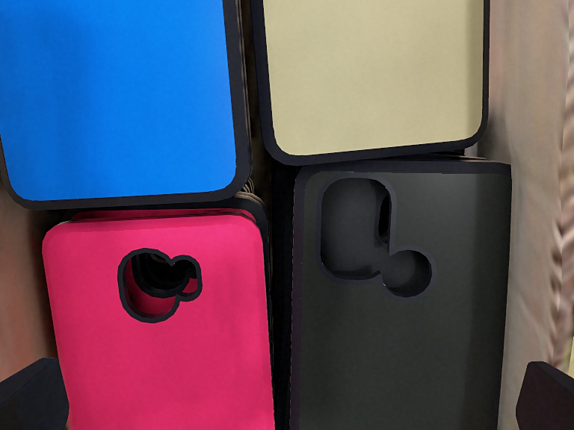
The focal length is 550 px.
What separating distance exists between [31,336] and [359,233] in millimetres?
118

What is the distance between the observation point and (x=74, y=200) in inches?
6.53

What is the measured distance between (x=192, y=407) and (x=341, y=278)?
0.07 meters

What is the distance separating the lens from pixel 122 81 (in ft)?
0.51

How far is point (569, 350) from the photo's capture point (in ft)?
0.51

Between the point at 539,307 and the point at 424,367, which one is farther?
the point at 424,367

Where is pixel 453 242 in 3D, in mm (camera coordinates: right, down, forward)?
(56, 9, 183)

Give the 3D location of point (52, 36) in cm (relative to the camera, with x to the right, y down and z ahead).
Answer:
(-6.5, -5.0, 15.3)

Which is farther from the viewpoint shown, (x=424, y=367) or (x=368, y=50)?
(x=424, y=367)

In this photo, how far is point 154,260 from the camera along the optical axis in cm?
21.4

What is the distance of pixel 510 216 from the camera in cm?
18.3

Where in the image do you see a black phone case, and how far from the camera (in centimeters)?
[375,383], 19.4 centimeters

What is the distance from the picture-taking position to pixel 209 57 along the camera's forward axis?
6.05 inches

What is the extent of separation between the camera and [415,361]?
19.2 cm

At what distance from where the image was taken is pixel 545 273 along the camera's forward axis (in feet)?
0.52

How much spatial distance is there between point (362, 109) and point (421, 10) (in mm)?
34

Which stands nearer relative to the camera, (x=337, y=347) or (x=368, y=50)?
(x=368, y=50)

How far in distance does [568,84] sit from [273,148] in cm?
8.3
